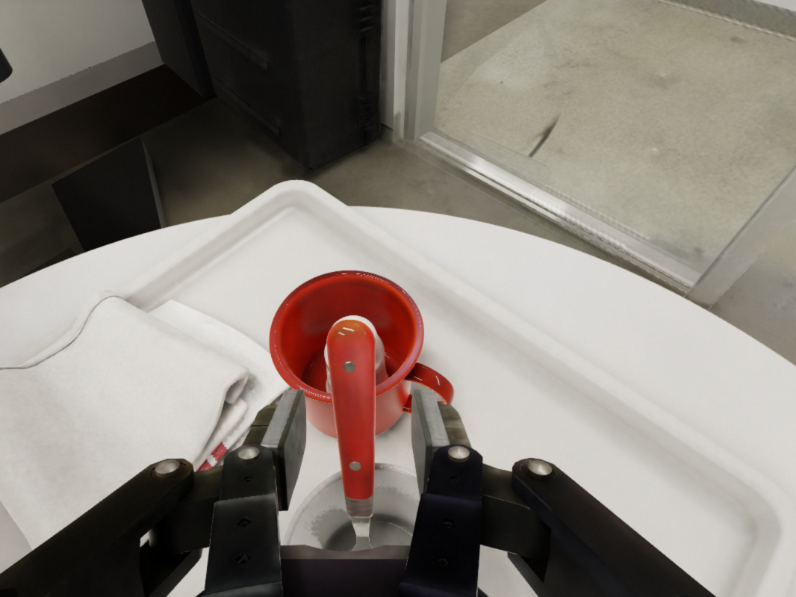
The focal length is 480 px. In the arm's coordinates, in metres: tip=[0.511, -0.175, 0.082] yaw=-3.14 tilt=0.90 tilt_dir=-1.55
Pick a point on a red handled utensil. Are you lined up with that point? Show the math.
Red handled utensil: at (351, 368)
Spot straight below the gripper: (363, 452)
Gap right in the image ≈ -0.003 m
Gap up in the image ≈ 0.019 m
Image right, in the arm's axes = (cos(yaw), sin(yaw)) = (cos(-3.14), sin(-3.14)) = (-1.000, -0.002)
Image up, in the arm's axes = (-sin(yaw), cos(yaw)) = (0.002, -1.000)
Move = gap right × image right + gap up × image up = -0.003 × (-1.000, -0.002) + 0.019 × (0.002, -1.000) = (0.003, -0.019) m
Target = tip + move = (0.511, -0.175) + (0.003, -0.019) = (0.514, -0.194) m
Length of the move = √(0.003² + (-0.019)²) = 0.019 m
Lined up (within 0.02 m)? 0.019 < 0.02, so yes
